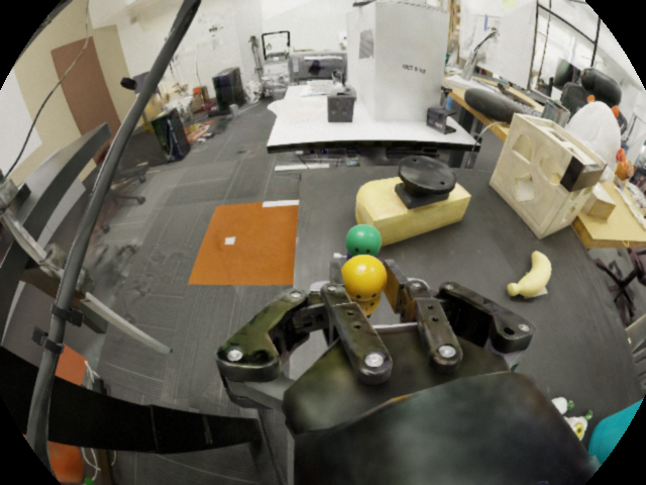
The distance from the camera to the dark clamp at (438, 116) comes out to 65.2cm.
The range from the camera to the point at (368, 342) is 7.7cm.
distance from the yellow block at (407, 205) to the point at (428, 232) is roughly 6.5cm
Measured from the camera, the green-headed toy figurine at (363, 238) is 21.6cm away.
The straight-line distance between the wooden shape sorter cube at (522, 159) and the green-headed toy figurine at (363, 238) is 30.1cm.
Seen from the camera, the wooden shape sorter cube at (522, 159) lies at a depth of 27.3cm.
